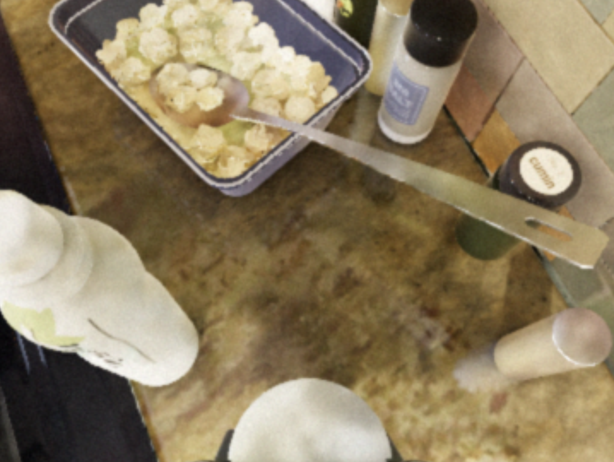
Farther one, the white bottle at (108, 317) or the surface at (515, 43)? The surface at (515, 43)
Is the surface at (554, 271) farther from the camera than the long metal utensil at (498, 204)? Yes
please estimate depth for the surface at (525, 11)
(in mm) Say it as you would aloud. Two hundred ninety-one millimetres
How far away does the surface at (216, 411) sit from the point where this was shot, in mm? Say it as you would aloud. Three hundred eleven millimetres
